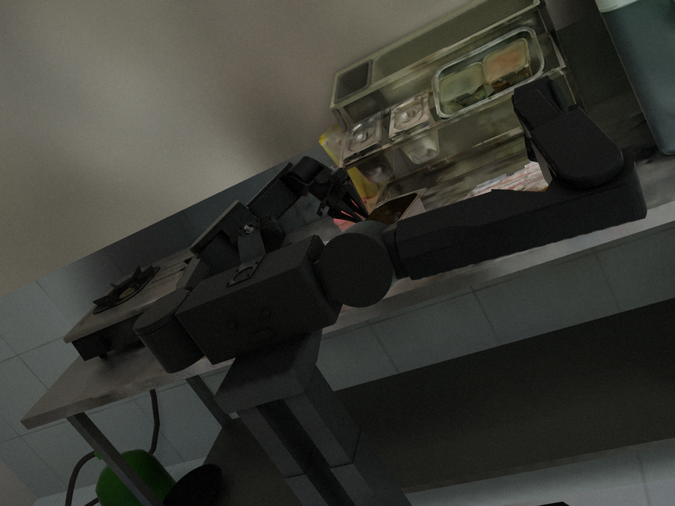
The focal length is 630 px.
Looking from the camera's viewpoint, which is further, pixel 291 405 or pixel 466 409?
pixel 466 409

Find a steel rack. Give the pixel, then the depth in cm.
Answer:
[401,73], 160.5 cm

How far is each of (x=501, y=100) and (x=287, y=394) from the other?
0.855 m

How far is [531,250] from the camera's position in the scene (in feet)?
4.054

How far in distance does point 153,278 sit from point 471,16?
1.253m

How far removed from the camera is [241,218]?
145.9 cm

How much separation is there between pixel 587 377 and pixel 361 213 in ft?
2.901

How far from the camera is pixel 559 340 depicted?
2020 mm

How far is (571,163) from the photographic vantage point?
83.2 centimetres

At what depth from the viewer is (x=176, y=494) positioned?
2.351 meters

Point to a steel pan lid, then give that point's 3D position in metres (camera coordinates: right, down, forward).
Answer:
(401,120), at (0.160, -0.332, 1.572)

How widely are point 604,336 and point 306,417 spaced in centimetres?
127.7

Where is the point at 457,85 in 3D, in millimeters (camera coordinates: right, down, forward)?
(283, -395, 1476)

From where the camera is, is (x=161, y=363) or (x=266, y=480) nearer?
(x=161, y=363)

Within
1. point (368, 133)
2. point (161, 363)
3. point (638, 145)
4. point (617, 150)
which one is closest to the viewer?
point (617, 150)

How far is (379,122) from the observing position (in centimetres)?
162.4

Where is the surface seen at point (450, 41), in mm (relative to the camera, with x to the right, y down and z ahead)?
(305, -571, 1688)

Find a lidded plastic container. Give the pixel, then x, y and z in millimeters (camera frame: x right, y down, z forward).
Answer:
(500,63), at (374, -435, 1438)

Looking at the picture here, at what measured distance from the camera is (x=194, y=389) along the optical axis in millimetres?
2568

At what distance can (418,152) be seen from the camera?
5.096 feet

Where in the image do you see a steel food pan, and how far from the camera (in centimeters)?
(372, 169), 160.3 centimeters
